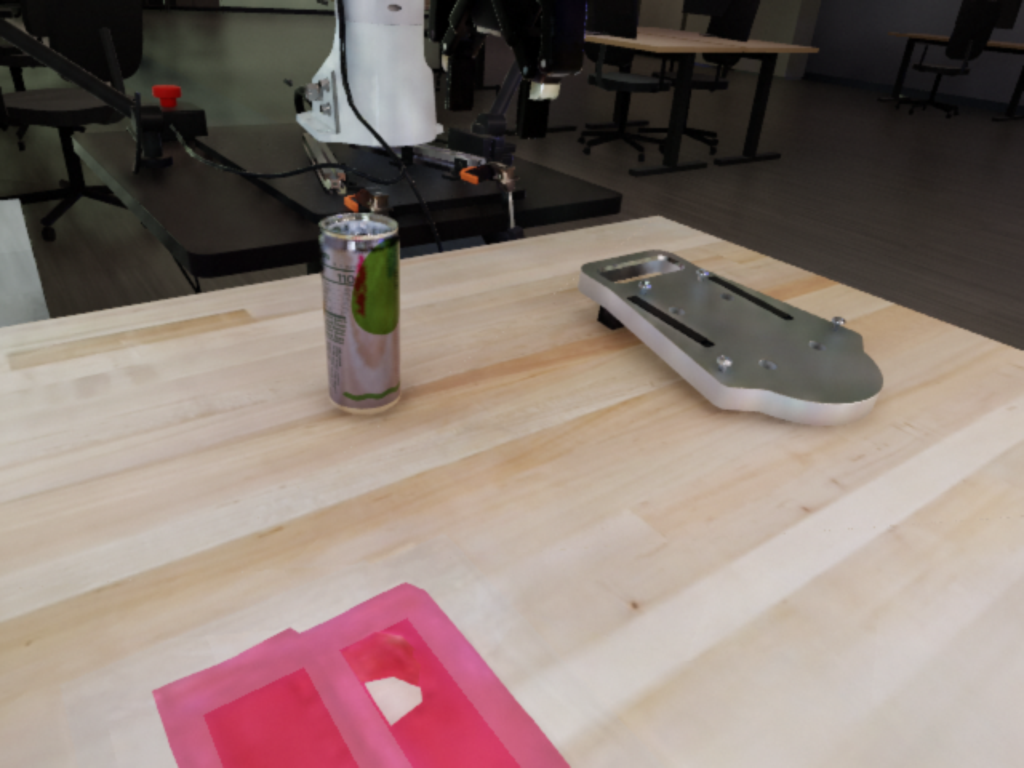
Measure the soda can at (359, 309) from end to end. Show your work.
Physical size ≈ 14.0 cm
Edge pixels: (358, 213), (361, 414)
Size in pixels = √((361 − 358)² + (414 − 213)²) = 201 px
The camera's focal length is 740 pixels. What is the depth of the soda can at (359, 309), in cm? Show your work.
Distance = focal length × physical size ÷ size in pixels = 740 × 14.0 ÷ 201 = 51.5 cm
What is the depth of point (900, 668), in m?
0.363
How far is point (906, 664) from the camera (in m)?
0.365
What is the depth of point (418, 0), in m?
0.905
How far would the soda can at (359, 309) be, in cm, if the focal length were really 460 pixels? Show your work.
Distance = focal length × physical size ÷ size in pixels = 460 × 14.0 ÷ 201 = 32.0 cm
